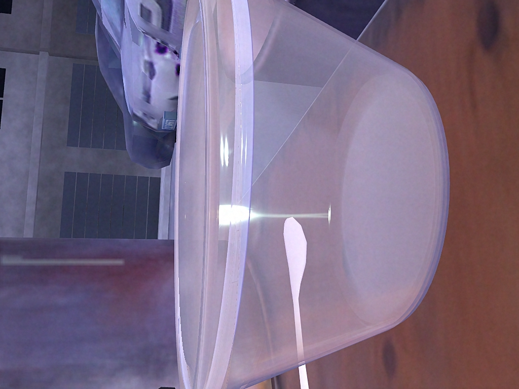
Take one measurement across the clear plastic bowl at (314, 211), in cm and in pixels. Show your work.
Actual span: about 9.0 cm
Edge pixels: (337, 350), (341, 31)
Apparent span = sqrt((341 - 337)^2 + (350 - 31)^2) = 319 px
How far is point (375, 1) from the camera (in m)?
0.327
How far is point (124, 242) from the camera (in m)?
0.419
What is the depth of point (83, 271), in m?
0.363
